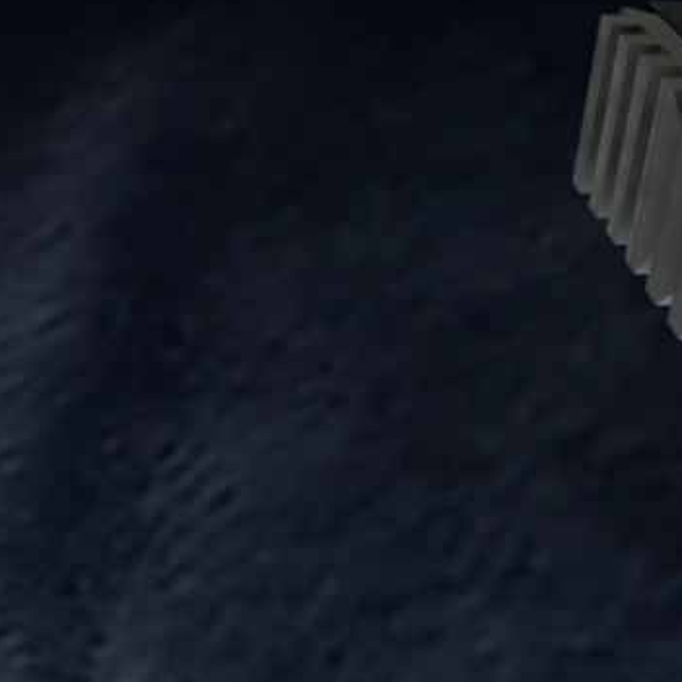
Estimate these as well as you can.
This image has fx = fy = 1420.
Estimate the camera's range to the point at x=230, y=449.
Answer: 7.2 inches
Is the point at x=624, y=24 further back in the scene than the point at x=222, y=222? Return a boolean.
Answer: false
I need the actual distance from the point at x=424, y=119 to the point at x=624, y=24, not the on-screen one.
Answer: 3.3 inches
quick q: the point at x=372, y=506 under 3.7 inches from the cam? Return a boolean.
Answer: false
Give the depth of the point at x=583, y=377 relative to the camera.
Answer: 6.9 inches
